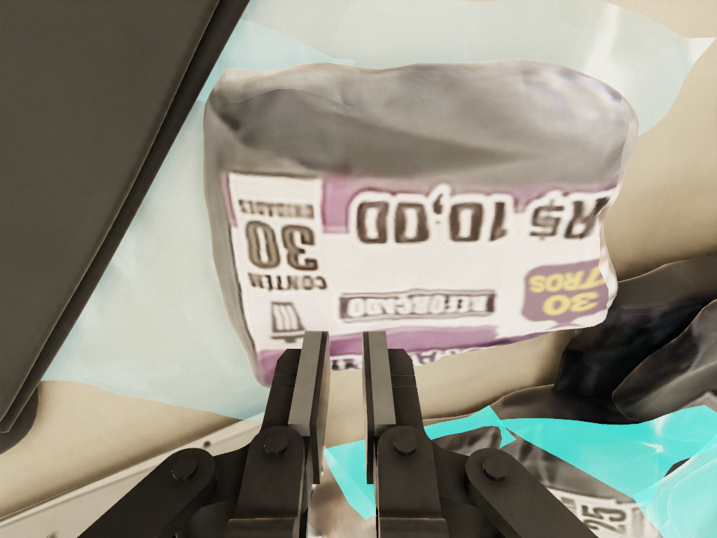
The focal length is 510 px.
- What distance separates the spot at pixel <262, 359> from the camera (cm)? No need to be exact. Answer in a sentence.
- The spot at pixel <262, 359> sits about 21 centimeters away.
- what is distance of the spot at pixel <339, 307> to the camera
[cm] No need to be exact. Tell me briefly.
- About 19 centimeters from the camera.
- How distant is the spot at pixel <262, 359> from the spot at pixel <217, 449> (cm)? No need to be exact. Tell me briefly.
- Just about 8 centimeters.
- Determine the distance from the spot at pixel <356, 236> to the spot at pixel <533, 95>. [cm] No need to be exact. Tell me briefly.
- Roughly 7 centimeters.
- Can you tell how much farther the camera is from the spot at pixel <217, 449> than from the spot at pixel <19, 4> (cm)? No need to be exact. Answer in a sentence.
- The spot at pixel <217, 449> sits 11 centimeters further back.
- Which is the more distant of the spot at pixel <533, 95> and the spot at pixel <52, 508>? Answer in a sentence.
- It would be the spot at pixel <52, 508>.
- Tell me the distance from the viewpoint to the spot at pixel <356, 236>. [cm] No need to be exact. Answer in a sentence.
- The depth is 16 centimeters.
